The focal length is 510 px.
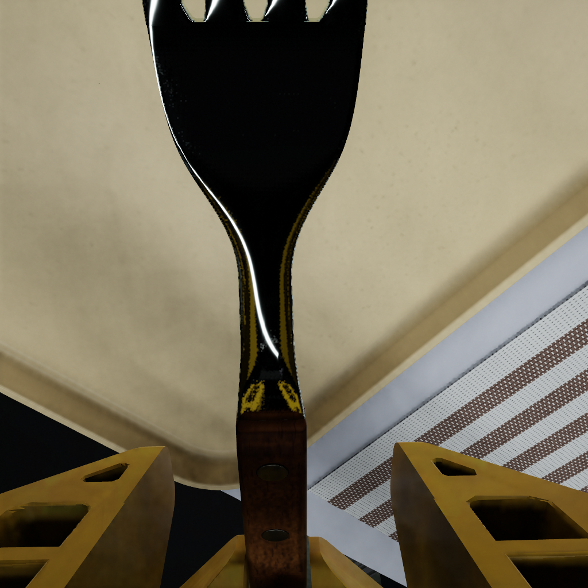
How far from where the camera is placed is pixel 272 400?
0.085 m

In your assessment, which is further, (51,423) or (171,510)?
(51,423)

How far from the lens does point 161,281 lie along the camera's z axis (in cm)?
18.3

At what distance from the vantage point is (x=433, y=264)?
182 mm

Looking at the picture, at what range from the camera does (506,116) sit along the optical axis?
0.509 feet

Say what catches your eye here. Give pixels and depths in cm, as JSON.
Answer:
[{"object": "fork", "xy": [282, 103], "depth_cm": 6.0}]

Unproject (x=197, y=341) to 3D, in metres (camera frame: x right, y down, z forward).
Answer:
(-0.037, 0.018, 0.198)

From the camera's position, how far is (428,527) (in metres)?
0.072

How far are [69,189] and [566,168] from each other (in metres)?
0.160

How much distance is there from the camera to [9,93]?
148mm

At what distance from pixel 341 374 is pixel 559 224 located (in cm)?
9.6

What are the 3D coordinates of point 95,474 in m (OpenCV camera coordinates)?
(-0.030, 0.028, 0.078)

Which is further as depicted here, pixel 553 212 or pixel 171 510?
pixel 553 212

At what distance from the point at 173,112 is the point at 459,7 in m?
0.114

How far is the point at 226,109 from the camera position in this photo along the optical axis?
0.199 ft

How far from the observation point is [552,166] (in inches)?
6.44

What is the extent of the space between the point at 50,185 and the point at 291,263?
125 mm

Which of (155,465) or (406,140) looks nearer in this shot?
(155,465)
